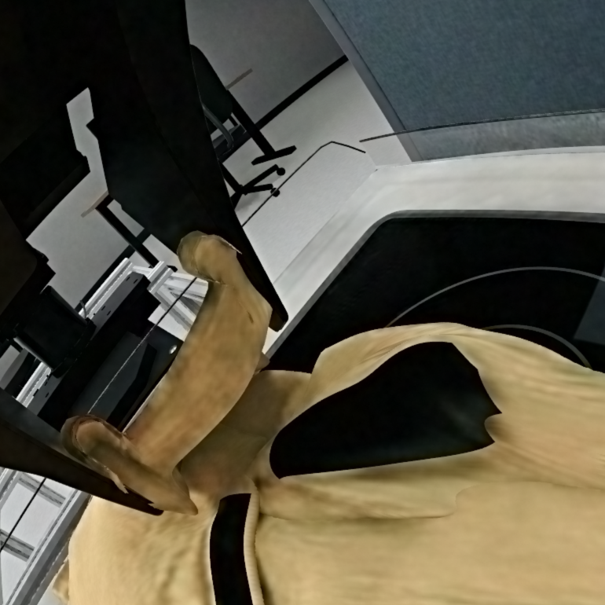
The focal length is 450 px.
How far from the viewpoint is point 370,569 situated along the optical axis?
0.084 m

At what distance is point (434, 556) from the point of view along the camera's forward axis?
0.078 metres

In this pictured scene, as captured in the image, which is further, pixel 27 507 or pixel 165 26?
pixel 27 507

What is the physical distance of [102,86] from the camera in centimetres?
9.6

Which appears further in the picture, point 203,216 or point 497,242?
point 497,242

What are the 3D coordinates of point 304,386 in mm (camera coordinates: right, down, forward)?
(0, 27, 145)

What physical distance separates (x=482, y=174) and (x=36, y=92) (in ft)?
0.582

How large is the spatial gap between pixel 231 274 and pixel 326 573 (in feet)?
0.254

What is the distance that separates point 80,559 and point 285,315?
0.120 meters

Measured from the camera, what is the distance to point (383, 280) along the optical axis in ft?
0.561

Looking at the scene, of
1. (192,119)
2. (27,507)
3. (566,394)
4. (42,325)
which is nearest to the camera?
(566,394)

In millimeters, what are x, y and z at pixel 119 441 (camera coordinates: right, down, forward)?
(-47, 34, 105)

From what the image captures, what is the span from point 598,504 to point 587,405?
0.068ft

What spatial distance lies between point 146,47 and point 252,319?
0.076 meters

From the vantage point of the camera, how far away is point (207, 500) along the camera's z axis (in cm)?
13.7

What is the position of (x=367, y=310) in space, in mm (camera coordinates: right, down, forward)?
(24, 3, 163)

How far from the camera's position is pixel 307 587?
0.295 ft

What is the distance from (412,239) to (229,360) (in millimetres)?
97

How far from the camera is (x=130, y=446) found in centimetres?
10.5

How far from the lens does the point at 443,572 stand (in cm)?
7.4

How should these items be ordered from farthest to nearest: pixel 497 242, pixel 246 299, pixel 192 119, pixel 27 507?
pixel 27 507 → pixel 497 242 → pixel 246 299 → pixel 192 119

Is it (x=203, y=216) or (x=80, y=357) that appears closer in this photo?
(x=203, y=216)

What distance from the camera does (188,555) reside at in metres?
0.114
